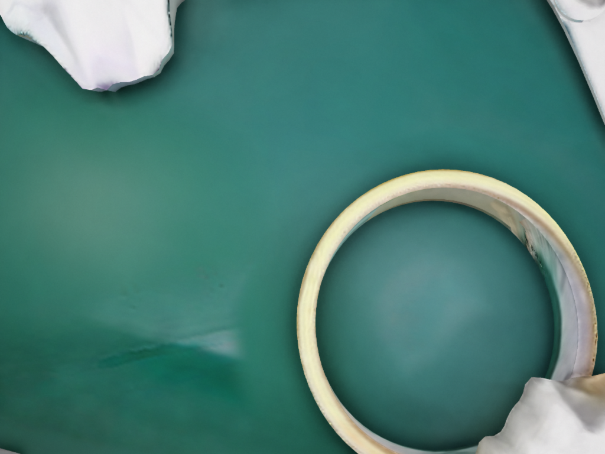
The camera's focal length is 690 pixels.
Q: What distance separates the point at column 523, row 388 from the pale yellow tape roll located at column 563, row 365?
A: 17 millimeters
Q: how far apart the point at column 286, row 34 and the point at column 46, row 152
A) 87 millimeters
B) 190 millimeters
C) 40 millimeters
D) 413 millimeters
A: A
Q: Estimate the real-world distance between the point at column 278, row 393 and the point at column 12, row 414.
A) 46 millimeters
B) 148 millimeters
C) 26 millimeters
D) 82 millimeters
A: D
